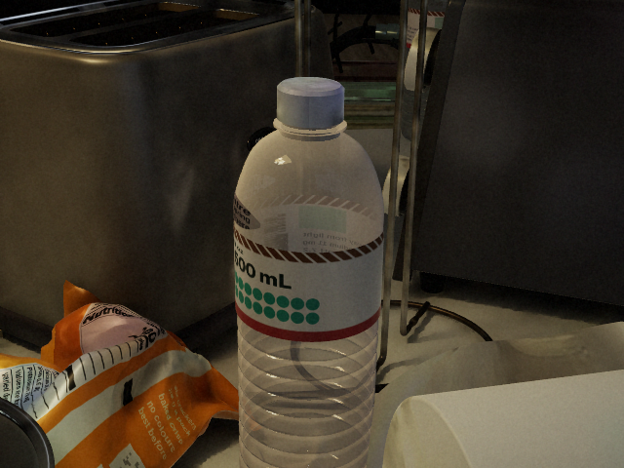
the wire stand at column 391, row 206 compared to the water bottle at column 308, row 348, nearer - the water bottle
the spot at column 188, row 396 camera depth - 46.3 centimetres
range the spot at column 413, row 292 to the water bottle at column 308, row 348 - 27.2 centimetres
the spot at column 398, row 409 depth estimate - 33.4 centimetres
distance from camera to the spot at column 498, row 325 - 59.6 centimetres
